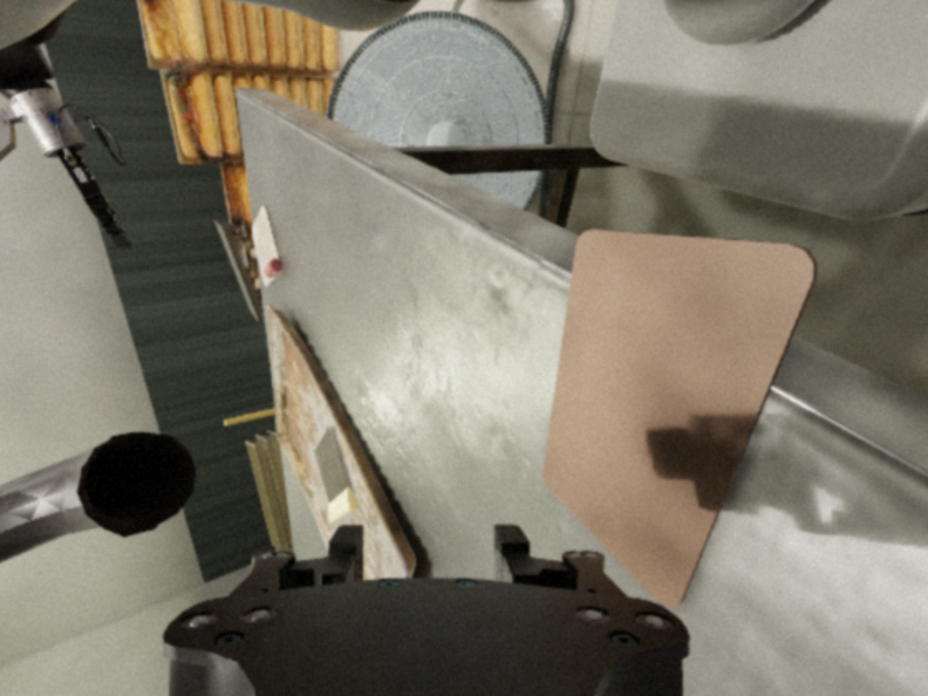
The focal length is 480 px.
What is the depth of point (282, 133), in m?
0.54
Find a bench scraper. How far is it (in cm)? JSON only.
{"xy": [327, 451], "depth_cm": 67.0}
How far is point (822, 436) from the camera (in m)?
0.14
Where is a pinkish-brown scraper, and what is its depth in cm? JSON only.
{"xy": [628, 375], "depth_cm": 19.3}
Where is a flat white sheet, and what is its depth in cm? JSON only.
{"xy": [262, 219], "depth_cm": 70.6}
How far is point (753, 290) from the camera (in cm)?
14.6
